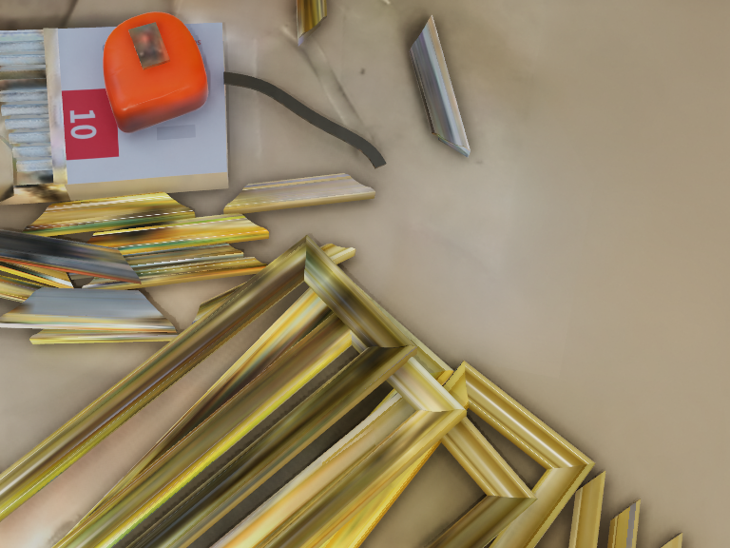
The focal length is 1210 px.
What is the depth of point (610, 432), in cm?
84.5
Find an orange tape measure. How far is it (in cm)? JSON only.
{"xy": [152, 92], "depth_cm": 82.8}
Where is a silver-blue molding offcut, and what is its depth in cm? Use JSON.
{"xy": [432, 64], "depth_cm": 91.6}
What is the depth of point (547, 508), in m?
0.816
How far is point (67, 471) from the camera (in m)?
0.811
